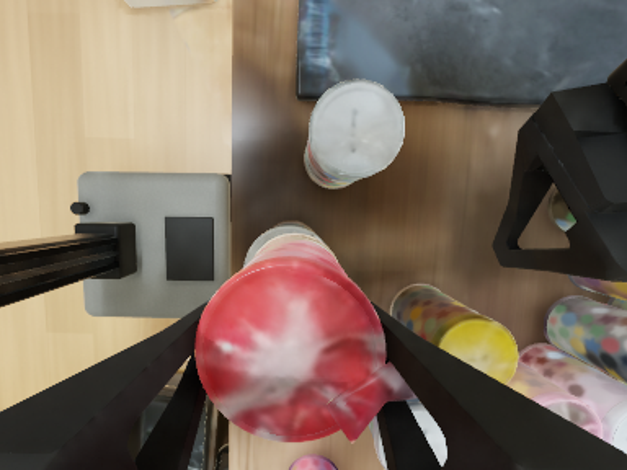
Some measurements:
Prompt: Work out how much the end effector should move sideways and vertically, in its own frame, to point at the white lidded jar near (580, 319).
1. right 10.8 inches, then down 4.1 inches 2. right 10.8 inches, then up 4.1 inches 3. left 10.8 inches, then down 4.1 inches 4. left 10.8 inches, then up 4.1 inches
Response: 1

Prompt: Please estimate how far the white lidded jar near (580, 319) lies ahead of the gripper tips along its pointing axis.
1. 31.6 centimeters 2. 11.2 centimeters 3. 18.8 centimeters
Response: 2

